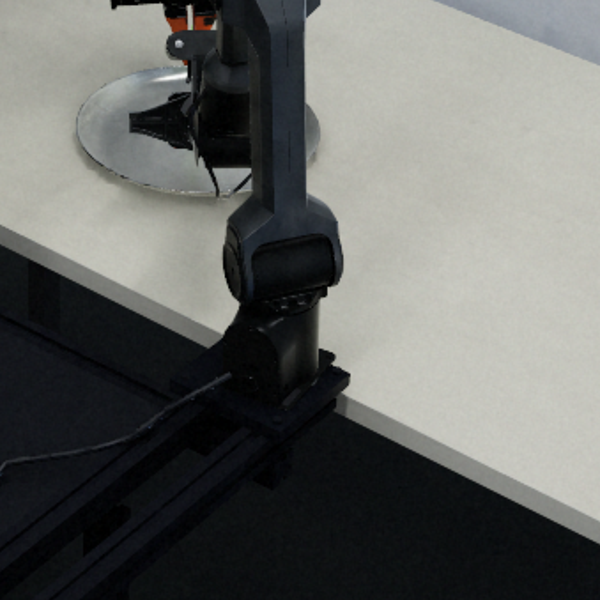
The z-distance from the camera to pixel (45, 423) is 2.15 metres.
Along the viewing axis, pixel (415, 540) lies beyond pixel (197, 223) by 0.76 metres.
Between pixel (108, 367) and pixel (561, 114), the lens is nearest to pixel (108, 367).
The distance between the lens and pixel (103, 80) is 2.64 metres.
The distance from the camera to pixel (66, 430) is 2.14 metres.
